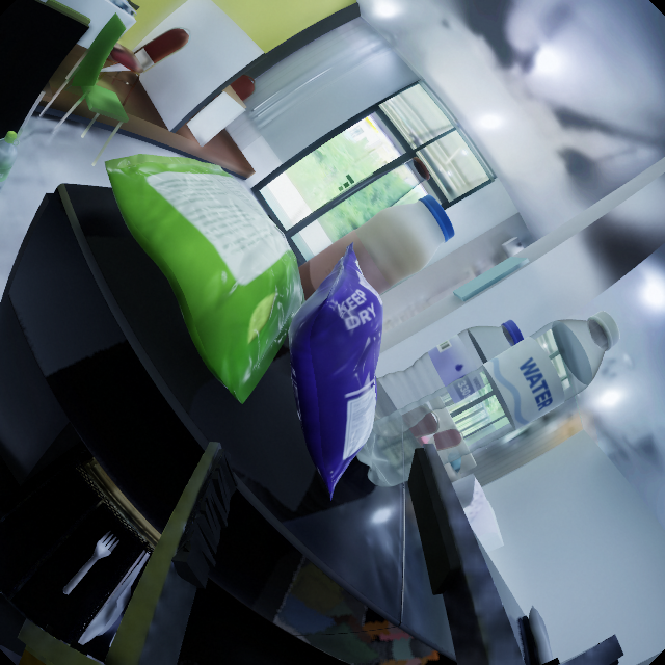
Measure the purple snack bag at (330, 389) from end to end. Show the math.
Real size ≈ 12.6 cm
Opposite edges: (323, 480), (341, 257)
Apparent size = √((341 − 323)² + (480 − 257)²) = 224 px
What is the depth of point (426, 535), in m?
0.08
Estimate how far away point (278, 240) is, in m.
0.16
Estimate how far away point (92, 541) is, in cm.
28.6
